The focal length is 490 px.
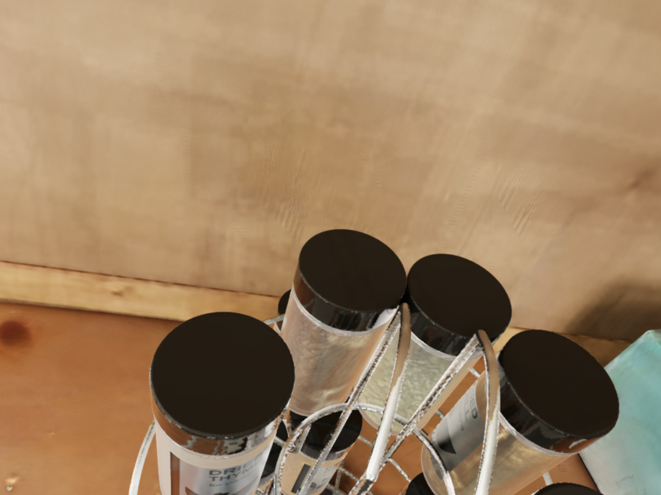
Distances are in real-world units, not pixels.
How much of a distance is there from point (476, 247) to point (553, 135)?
0.330ft

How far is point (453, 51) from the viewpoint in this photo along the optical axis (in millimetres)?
286

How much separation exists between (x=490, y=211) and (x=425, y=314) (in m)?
0.204

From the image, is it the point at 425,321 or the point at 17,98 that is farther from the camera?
the point at 17,98

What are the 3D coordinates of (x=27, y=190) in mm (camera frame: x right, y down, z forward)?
(-209, -40, 336)

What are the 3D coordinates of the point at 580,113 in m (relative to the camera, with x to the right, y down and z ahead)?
(0.159, -0.085, 0.314)

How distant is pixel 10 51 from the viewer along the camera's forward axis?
0.276 metres

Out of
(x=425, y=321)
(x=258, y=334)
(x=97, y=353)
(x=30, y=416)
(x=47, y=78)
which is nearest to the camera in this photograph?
(x=258, y=334)

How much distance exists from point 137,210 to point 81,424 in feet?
0.531

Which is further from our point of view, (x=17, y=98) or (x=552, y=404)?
(x=17, y=98)

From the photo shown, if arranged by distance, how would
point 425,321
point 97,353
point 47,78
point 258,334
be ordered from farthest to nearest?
1. point 97,353
2. point 47,78
3. point 425,321
4. point 258,334

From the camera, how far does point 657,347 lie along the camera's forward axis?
0.355m

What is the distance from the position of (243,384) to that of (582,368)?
0.412 feet

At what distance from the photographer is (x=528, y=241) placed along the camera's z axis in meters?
0.382

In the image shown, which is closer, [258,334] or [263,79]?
[258,334]

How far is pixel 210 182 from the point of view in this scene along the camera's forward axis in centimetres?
33.7

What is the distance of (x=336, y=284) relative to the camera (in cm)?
18.4

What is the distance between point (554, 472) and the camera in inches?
16.04

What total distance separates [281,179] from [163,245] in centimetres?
11.1

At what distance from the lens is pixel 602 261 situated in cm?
40.0

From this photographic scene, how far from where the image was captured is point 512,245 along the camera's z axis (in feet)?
1.263

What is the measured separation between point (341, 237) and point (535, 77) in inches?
7.14

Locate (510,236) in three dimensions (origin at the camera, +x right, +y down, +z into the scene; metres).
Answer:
(0.140, -0.009, 0.378)
